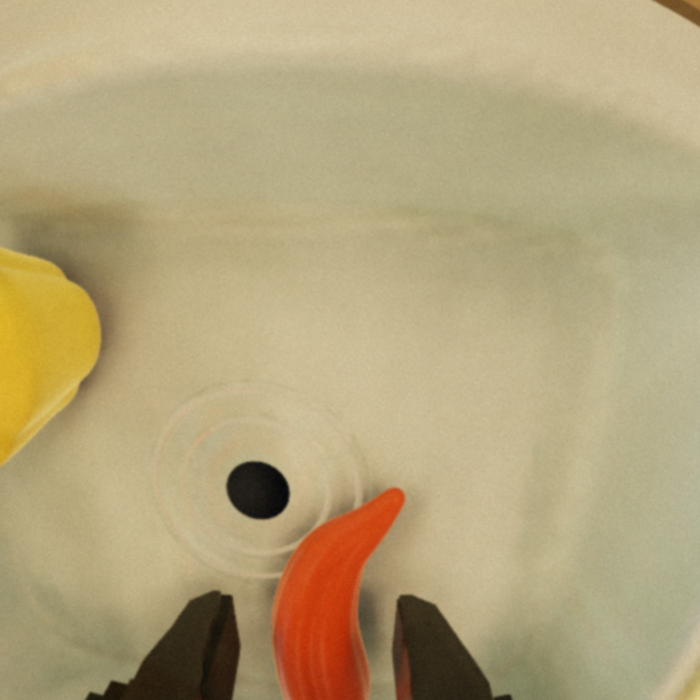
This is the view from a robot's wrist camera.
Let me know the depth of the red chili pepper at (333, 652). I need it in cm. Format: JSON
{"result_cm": 8.7}
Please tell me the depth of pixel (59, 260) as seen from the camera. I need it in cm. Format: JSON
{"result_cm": 9.6}
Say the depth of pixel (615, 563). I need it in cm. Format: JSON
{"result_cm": 8.9}
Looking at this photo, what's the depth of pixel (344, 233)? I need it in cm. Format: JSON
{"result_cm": 9.9}
